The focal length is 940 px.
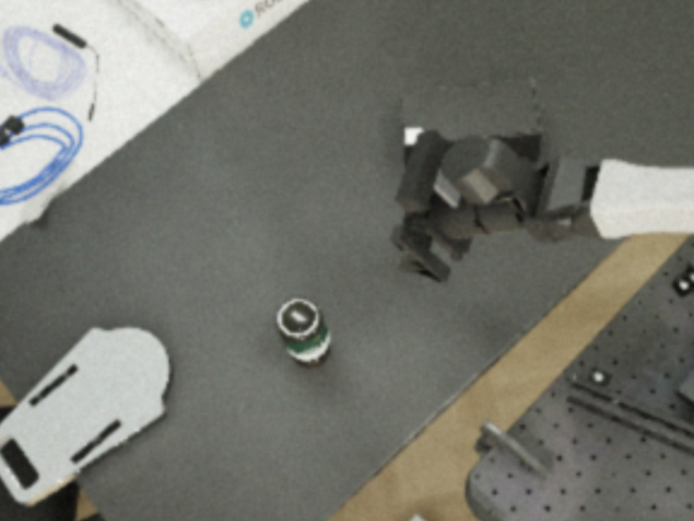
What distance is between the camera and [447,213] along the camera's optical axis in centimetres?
106.5

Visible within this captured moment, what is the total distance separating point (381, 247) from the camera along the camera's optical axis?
1.398 m

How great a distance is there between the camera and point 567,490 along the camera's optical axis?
1.206 meters

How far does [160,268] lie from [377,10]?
587 millimetres

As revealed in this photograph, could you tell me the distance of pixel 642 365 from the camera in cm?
126.8

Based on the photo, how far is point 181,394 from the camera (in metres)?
1.325

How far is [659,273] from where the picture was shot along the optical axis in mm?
1324

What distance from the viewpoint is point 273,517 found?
1232 mm

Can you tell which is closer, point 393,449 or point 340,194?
point 393,449

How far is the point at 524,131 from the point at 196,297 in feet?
1.771

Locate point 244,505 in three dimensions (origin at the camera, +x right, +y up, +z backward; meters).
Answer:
(-0.137, -0.325, -1.243)

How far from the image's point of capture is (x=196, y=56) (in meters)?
1.561

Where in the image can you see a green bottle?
[309,331]

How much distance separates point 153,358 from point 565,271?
1.970 feet

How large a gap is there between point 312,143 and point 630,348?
57.3 cm

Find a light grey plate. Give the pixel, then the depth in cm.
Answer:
[83, 416], 130.5 cm

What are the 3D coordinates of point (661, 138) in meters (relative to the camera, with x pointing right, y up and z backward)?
(0.470, 0.183, -1.431)

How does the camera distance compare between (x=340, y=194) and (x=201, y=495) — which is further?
(x=340, y=194)
